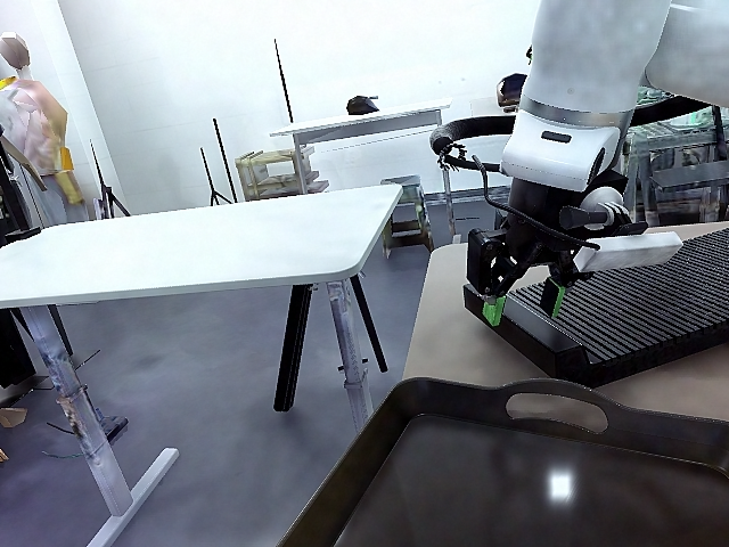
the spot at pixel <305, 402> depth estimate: 81.9 inches
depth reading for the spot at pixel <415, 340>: 24.5 inches
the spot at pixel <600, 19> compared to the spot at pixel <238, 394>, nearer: The spot at pixel <600, 19>
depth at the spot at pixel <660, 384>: 18.8 inches
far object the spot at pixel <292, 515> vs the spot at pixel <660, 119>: The spot at pixel <292, 515>
